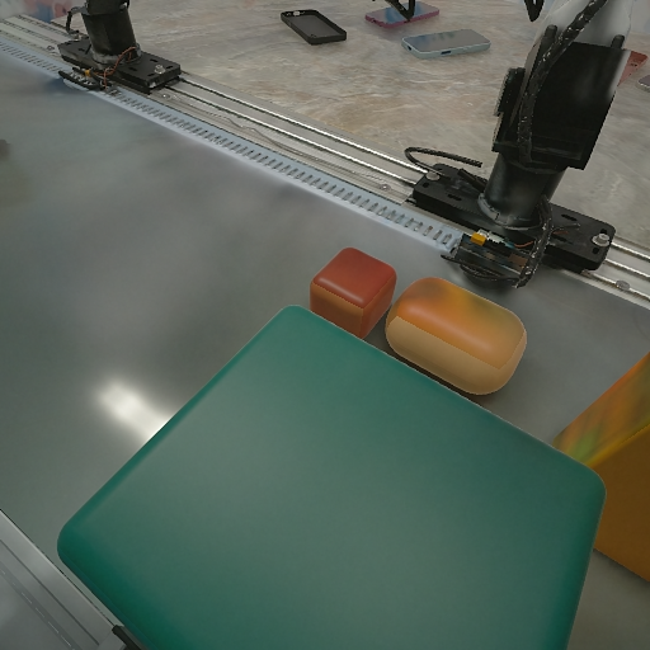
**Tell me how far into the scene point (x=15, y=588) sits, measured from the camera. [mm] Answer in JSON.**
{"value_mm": 242}

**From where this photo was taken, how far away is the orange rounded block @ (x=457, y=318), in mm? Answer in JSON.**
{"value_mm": 303}

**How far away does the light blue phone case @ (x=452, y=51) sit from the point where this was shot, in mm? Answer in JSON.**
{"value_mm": 735}

